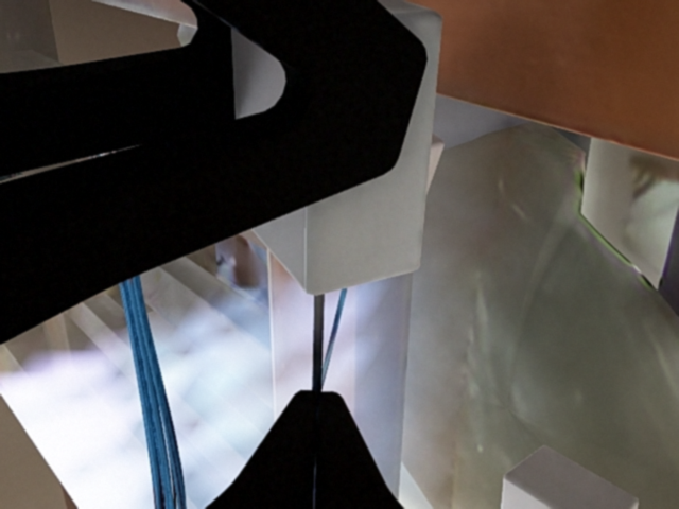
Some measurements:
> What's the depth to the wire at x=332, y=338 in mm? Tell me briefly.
Measured from the camera, the wire at x=332, y=338 is 223 mm away.
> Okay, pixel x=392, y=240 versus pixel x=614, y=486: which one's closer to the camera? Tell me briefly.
Between pixel x=392, y=240 and pixel x=614, y=486, the one that comes first in depth is pixel x=392, y=240.
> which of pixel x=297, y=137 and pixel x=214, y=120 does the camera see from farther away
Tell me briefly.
Between pixel x=297, y=137 and pixel x=214, y=120, the more distant from the lens is pixel x=214, y=120.
